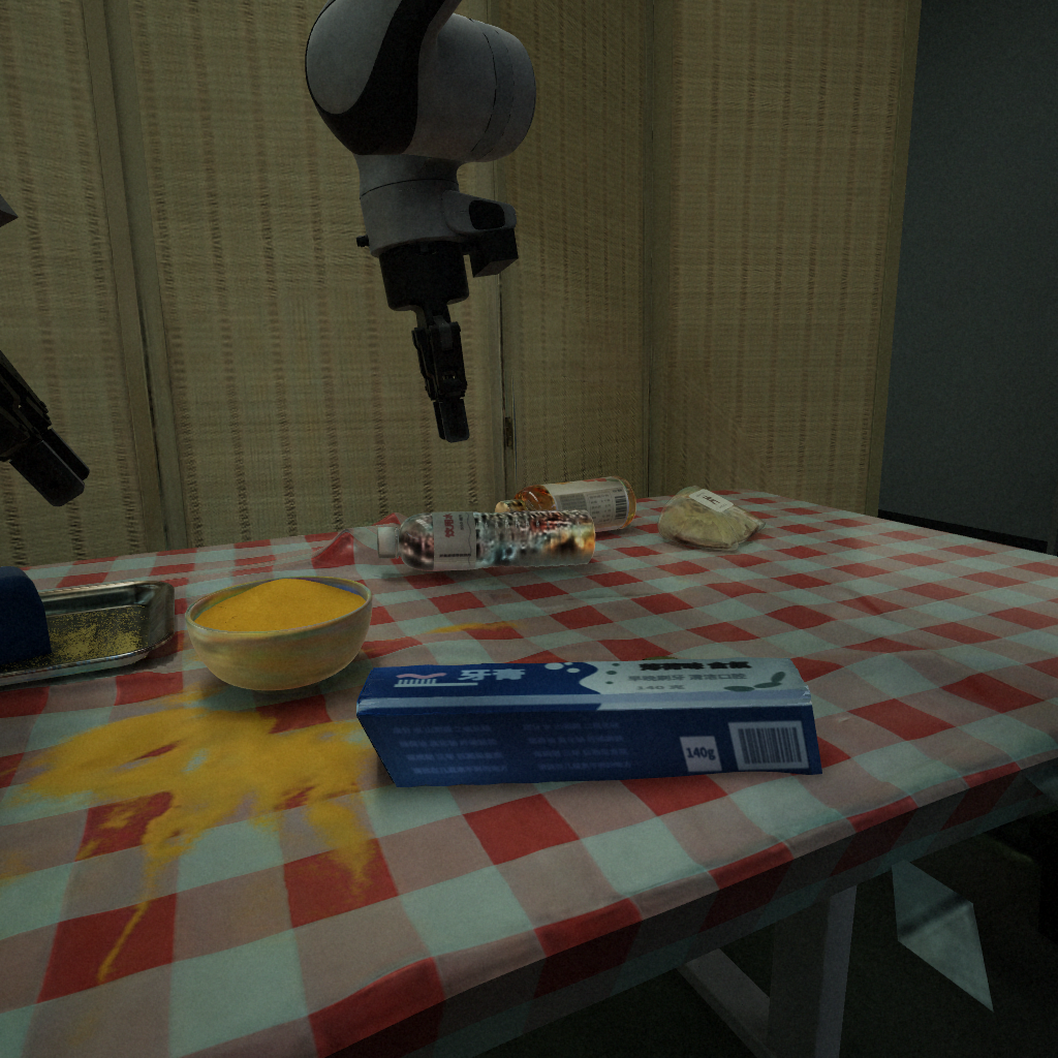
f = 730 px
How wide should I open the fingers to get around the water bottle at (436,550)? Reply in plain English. Just about 0.053 m.
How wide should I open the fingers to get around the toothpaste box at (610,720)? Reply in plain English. Just about 0.060 m.
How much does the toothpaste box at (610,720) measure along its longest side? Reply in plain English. Approximately 0.218 m.
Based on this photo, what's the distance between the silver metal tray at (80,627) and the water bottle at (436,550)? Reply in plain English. It comes to 0.295 m.
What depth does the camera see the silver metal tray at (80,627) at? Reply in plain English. It's 0.576 m away.
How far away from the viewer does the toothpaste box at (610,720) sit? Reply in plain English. It's about 0.351 m away.
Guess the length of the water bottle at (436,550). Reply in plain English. I'd guess 0.193 m.
